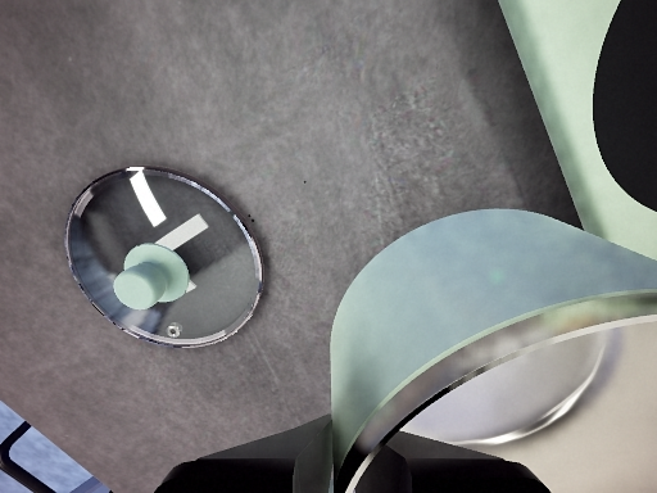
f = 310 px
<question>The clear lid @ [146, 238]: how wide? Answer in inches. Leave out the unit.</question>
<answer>6</answer>
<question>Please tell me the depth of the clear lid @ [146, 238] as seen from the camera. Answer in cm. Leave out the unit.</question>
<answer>23</answer>
